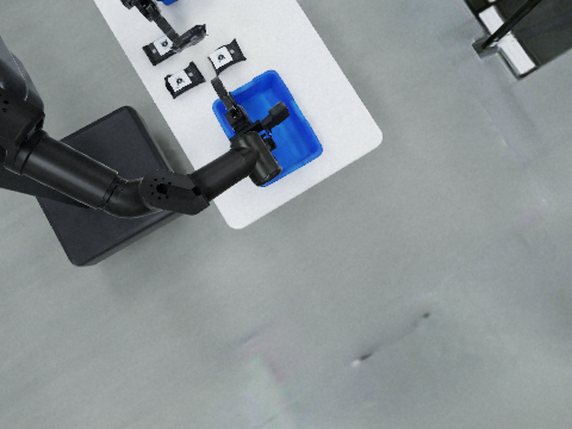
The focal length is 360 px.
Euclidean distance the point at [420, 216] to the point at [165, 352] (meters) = 1.53
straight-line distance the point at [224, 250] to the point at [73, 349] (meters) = 0.94
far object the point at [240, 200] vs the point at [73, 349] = point at [73, 349]
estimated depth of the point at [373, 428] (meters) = 1.89
